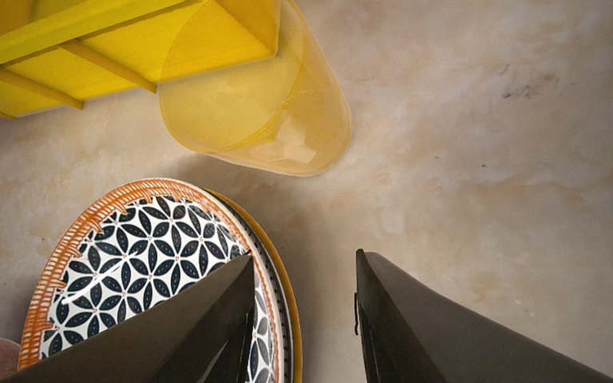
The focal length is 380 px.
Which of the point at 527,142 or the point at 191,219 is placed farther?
the point at 191,219

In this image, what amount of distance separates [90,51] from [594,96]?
31.9 cm

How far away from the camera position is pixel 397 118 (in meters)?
0.230

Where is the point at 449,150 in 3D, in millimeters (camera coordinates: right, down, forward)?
(80, -23, 212)

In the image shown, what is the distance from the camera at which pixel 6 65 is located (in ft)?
1.026

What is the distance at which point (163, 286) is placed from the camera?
25.1cm

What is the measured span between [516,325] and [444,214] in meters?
0.063

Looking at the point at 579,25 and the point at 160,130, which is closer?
the point at 579,25

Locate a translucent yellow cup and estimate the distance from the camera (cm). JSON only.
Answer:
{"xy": [248, 54], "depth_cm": 22.4}

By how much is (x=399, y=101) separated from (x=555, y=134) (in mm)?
84

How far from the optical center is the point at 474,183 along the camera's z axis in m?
0.203

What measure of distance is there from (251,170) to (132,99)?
0.159 metres

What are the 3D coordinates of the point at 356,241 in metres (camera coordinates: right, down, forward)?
(0.030, 0.030, 0.225)

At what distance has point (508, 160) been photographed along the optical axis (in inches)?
7.78

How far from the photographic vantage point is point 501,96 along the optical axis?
0.206m

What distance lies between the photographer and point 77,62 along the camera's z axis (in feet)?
0.995

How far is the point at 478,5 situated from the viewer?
0.222 m

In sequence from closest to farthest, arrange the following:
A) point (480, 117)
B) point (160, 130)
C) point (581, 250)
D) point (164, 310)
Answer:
point (164, 310), point (581, 250), point (480, 117), point (160, 130)
